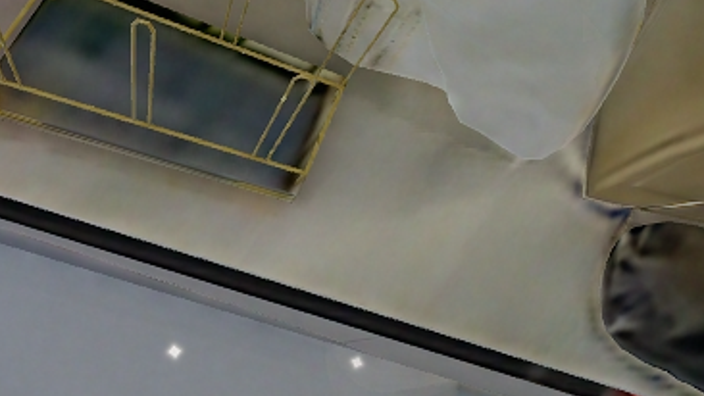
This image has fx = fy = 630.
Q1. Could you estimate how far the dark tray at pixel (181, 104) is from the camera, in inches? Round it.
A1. Along the camera's viewing axis, the dark tray at pixel (181, 104) is 18 inches out.

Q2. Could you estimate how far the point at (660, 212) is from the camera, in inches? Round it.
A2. Along the camera's viewing axis, the point at (660, 212) is 23 inches out.

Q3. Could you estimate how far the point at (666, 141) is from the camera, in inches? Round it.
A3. Along the camera's viewing axis, the point at (666, 141) is 19 inches out.

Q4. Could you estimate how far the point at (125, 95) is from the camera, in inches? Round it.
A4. Along the camera's viewing axis, the point at (125, 95) is 17 inches out.

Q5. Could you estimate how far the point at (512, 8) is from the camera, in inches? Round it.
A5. Along the camera's viewing axis, the point at (512, 8) is 13 inches out.

